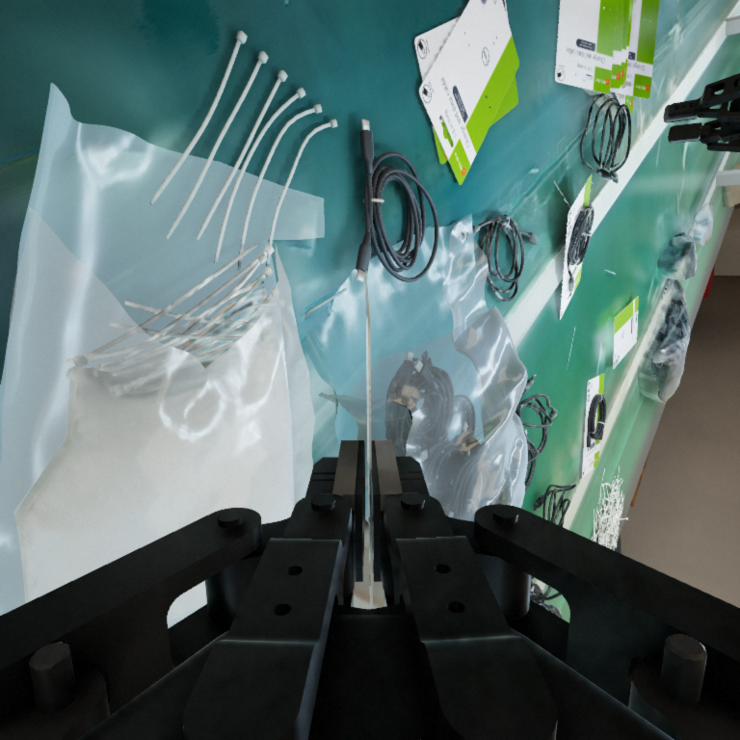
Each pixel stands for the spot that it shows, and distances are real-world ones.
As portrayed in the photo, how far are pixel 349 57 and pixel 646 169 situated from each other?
37.20 inches

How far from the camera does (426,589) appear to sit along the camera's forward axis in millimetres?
79

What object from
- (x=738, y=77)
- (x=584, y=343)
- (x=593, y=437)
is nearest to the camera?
(x=738, y=77)

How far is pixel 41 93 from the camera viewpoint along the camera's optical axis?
23.0 cm

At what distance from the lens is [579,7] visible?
655 mm

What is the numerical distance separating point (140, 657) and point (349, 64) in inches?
15.19

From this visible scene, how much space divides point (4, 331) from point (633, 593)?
249 millimetres

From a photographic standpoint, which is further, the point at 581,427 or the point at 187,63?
the point at 581,427

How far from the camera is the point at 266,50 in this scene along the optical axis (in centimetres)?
31.9

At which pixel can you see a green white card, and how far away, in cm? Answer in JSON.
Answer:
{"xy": [647, 39], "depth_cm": 73.2}

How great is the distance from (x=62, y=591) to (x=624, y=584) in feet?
0.30

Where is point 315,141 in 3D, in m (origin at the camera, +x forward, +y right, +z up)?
(0.359, -0.036, 0.151)

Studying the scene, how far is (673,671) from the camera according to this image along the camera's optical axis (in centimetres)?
7.4

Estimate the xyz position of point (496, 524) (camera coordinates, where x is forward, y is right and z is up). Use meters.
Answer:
(0.106, 0.025, -0.030)

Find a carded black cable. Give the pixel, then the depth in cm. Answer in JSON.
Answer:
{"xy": [594, 438], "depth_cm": 98.9}

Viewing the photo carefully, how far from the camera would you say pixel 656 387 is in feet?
4.16

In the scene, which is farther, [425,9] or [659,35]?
[659,35]

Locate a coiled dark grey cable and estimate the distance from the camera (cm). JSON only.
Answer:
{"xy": [375, 199], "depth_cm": 39.2}

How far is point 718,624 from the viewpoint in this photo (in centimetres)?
7.8

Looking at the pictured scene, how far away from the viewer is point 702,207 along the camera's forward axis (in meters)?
1.68
